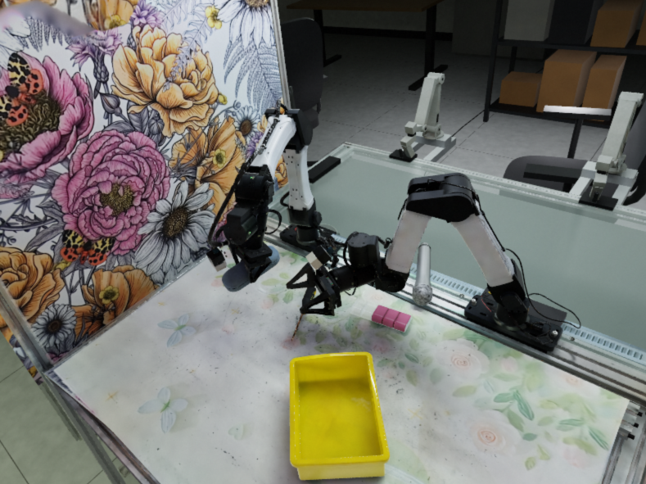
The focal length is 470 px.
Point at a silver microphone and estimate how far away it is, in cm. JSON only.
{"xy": [423, 296], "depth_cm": 118.8}
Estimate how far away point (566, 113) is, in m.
2.14
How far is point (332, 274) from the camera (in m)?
1.17
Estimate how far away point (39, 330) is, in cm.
124.7
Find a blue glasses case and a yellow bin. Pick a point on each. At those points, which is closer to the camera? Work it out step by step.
Blue glasses case: pixel (229, 281), depth: about 117.8 cm
Yellow bin: pixel (342, 435), depth: about 96.3 cm
Depths: 96.3 < 117.8
Closer: yellow bin
